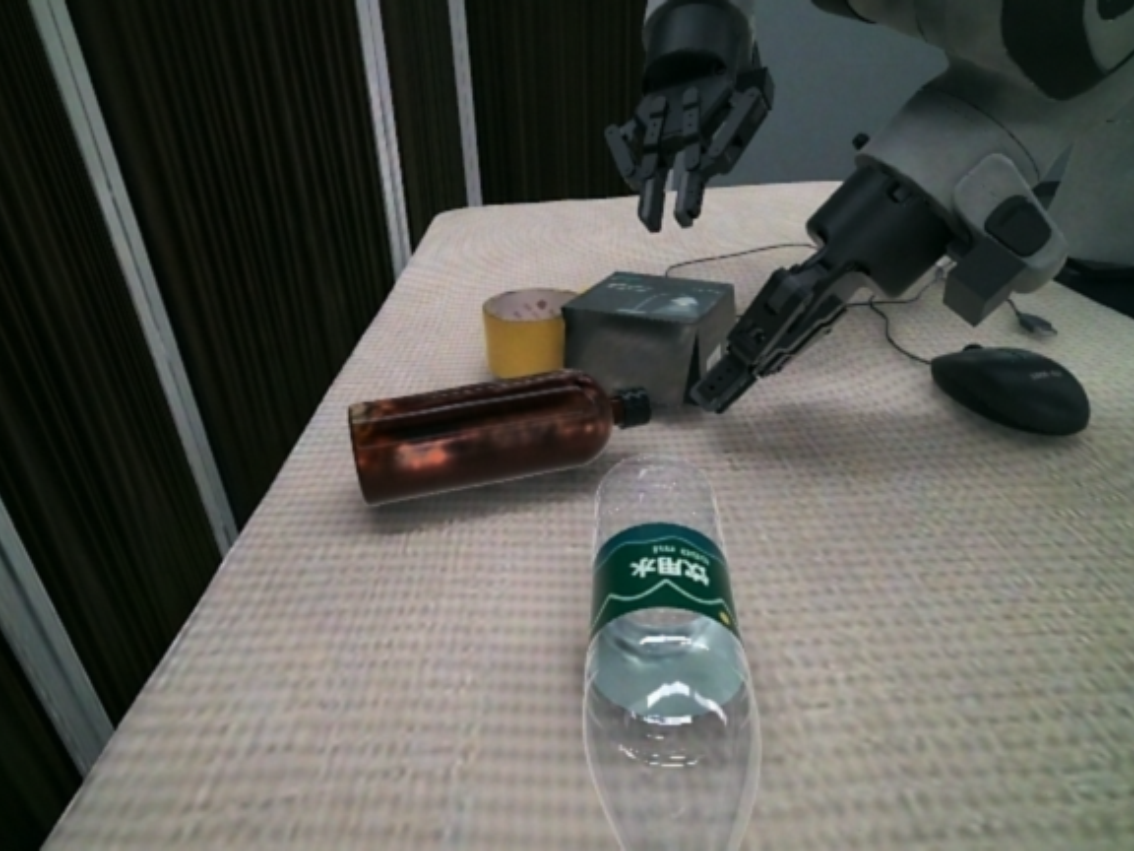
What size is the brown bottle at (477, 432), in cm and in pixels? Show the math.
Physical size ~ 17.4 cm
Edge pixels: (354, 456), (622, 405)
Size in the image = sqrt((622 - 354)**2 + (456 - 405)**2) = 273 px
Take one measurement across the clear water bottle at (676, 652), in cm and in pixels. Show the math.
Physical size ~ 5.8 cm
Edge pixels: (586, 652), (743, 652)
Size in the image = 743 - 586 = 157 px
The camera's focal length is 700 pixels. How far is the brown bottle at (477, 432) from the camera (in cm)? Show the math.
Depth = focal length * physical size / size in the image = 700 * 17.4 / 273 = 44.6 cm
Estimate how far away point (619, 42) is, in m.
1.746
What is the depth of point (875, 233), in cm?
40.6
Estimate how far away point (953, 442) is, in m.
0.466
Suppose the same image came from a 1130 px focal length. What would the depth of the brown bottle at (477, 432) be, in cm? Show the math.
Depth = focal length * physical size / size in the image = 1130 * 17.4 / 273 = 72.0 cm
